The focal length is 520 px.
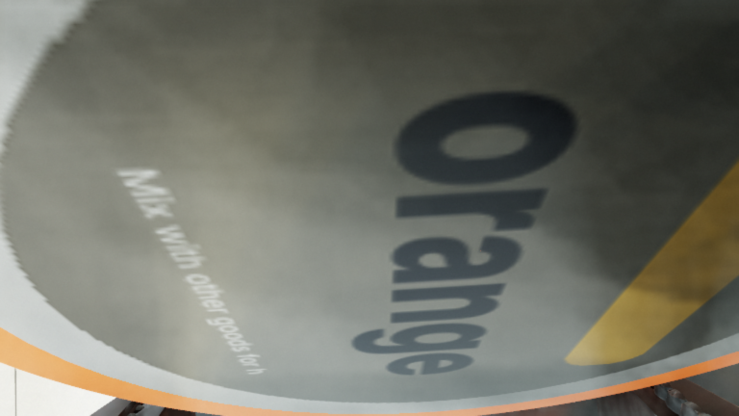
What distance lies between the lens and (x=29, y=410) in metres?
1.348

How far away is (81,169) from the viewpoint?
0.103 feet

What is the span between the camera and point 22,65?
25 mm

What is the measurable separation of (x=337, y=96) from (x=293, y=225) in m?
0.013

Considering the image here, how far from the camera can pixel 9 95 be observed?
0.087 feet

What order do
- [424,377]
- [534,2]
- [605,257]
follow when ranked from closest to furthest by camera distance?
[534,2]
[605,257]
[424,377]

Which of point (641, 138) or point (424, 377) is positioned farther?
point (424, 377)

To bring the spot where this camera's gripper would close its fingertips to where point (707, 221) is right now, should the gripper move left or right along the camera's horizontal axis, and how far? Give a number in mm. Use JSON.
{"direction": "right", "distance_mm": 22}

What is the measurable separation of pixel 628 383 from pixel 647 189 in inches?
2.19

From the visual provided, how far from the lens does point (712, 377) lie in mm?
110

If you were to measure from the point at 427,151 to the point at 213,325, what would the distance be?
0.102 ft

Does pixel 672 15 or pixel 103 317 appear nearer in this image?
pixel 672 15

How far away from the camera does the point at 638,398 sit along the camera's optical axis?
0.285 ft

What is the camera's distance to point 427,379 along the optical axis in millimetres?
71

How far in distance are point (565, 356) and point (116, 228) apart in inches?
2.16

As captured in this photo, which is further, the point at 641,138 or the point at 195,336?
the point at 195,336

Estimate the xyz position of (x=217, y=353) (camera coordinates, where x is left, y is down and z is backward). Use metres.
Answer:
(0.017, 0.016, -0.058)

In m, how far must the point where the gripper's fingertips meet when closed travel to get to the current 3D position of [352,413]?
0.020

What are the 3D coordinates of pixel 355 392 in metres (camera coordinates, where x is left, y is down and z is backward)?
(0.002, 0.026, -0.074)

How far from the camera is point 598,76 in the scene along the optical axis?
0.091 feet

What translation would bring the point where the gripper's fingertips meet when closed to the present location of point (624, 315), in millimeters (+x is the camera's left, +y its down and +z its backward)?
(-23, -26, 45)

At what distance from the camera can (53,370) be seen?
0.197ft

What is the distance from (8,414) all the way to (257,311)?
167.2 cm

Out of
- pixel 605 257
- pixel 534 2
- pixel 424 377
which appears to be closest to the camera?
pixel 534 2

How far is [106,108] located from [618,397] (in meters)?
0.096

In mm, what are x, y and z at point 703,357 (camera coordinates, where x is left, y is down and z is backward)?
(-45, 20, -70)
